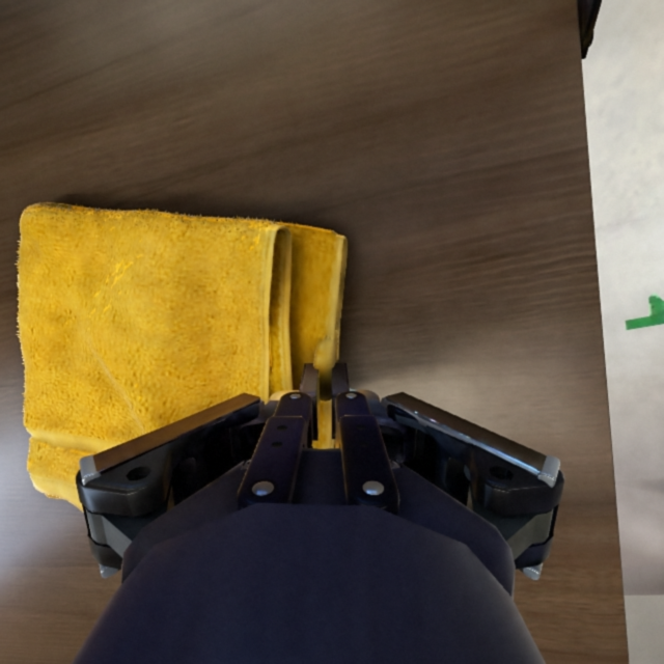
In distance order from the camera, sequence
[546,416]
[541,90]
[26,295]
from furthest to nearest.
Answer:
[26,295] > [546,416] > [541,90]

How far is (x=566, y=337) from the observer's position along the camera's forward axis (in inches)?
6.95

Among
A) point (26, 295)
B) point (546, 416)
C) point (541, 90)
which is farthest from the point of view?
point (26, 295)

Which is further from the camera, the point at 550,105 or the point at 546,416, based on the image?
the point at 546,416

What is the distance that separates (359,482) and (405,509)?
0.013 metres

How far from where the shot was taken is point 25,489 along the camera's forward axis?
10.10 inches

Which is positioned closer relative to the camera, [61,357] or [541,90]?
[541,90]

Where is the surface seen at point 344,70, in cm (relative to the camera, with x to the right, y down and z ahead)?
(0.6, -12.1, 17.7)

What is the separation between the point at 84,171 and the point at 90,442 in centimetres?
15.1

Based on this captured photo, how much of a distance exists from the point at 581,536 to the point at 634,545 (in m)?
0.966

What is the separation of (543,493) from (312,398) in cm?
8.3

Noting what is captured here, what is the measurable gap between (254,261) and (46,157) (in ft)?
0.484

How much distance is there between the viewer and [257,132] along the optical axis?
0.189m

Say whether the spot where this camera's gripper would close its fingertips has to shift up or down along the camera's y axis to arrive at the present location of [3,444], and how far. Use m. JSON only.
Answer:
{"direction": "down", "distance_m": 0.049}

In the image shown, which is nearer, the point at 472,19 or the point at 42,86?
the point at 472,19

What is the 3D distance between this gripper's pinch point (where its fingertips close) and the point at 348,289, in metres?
0.048

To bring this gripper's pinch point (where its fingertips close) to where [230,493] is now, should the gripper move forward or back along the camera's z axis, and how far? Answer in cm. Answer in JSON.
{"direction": "back", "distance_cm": 9.5}

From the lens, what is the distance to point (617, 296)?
0.802m

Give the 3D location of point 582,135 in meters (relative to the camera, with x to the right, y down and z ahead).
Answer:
(0.106, -0.083, 0.163)

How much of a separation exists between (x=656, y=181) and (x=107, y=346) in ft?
3.242

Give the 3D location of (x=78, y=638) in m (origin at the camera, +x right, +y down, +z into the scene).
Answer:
(-0.178, 0.215, 0.269)

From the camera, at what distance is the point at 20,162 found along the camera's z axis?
218mm

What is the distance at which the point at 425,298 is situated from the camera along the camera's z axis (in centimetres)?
18.6

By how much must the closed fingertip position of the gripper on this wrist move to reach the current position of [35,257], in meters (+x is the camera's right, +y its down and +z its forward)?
(-0.153, -0.064, 0.013)

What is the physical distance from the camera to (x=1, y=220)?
22.6cm

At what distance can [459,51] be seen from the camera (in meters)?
0.167

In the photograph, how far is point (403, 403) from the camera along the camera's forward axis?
0.135m
